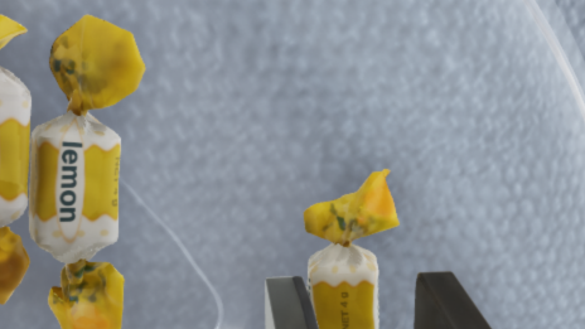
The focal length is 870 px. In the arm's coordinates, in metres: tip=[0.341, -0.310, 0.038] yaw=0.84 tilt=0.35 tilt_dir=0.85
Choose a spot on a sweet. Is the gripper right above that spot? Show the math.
Sweet: pixel (343, 324)
Going straight down, the gripper lands at: (340, 306)
Error right in the picture ≈ 0.001 m
Error up in the picture ≈ -0.004 m
Picture right, in the arm's axes = (cos(yaw), sin(yaw)) = (cos(0.84), sin(0.84)) = (0.667, 0.745)
Picture up, in the arm's axes = (-sin(yaw), cos(yaw)) = (-0.745, 0.667)
Move = error right * picture right + error up * picture up = 0.001 * (0.667, 0.745) + (-0.004) * (-0.745, 0.667) = (0.004, -0.002) m
Goal = tip + move = (0.341, -0.310) + (0.004, -0.002) = (0.345, -0.312) m
Length of the move = sqrt(0.004^2 + (-0.002)^2) = 0.004 m
Lined up (within 0.02 m)? 0.004 < 0.02, so yes
